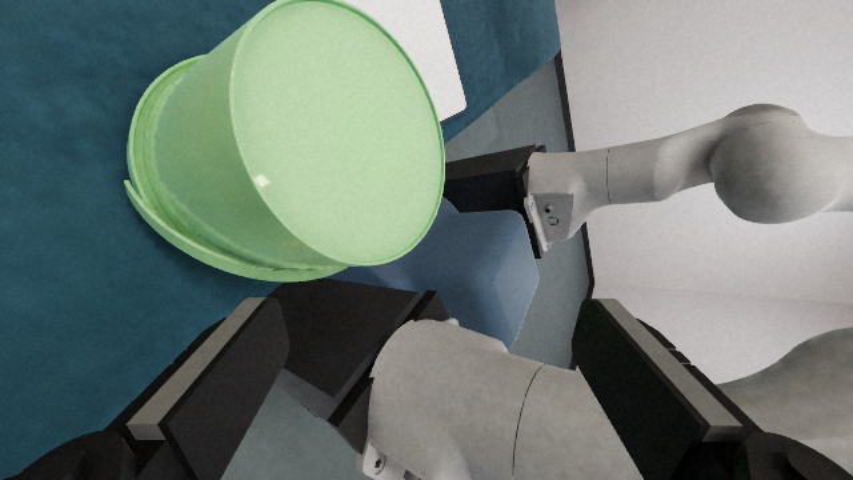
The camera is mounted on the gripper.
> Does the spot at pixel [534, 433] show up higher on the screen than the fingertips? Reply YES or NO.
NO
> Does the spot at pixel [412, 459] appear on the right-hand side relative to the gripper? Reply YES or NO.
NO
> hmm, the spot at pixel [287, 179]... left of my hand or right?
left
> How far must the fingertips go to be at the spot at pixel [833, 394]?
22.5 centimetres
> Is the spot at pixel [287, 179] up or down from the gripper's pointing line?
up
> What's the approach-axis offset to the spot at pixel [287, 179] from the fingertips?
3.6 centimetres
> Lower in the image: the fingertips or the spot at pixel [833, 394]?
the spot at pixel [833, 394]
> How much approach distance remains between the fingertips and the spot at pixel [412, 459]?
7.2 centimetres
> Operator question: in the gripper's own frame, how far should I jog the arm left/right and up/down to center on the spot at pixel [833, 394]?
20.9 centimetres right, 7.7 centimetres down
